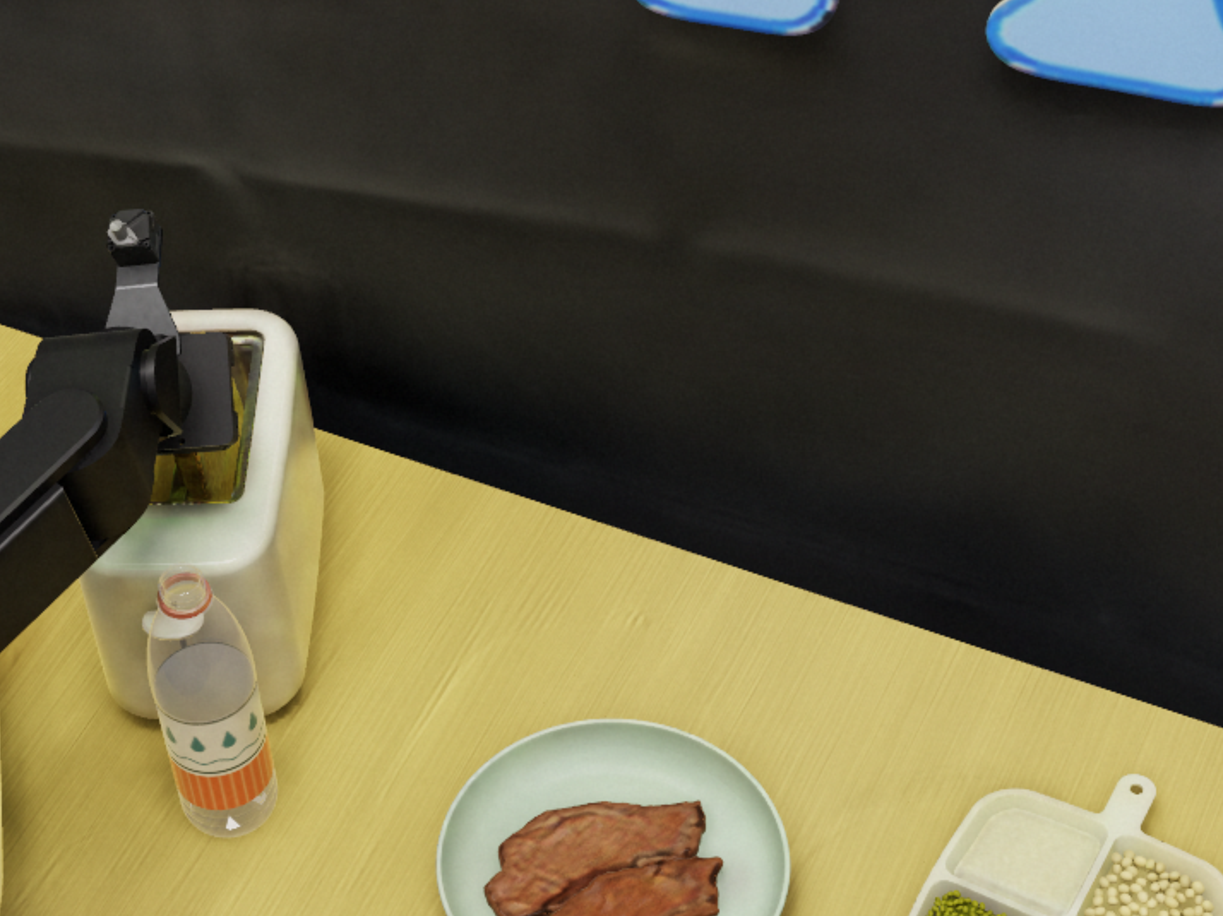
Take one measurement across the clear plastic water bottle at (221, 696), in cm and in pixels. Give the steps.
True size: about 6.1 cm
Opposite edges: (157, 712), (258, 687)
Size in the image = sqrt((258 - 157)^2 + (712 - 687)^2) = 104 px
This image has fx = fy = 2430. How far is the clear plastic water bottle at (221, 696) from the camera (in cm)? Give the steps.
Distance from the camera = focal length * true size / size in the image = 2430 * 6.1 / 104 = 142.5 cm
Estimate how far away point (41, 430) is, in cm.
126.0
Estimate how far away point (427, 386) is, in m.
1.758
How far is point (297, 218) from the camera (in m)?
1.689
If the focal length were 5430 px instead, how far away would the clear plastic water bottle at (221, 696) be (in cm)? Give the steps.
Distance from the camera = focal length * true size / size in the image = 5430 * 6.1 / 104 = 318.5 cm
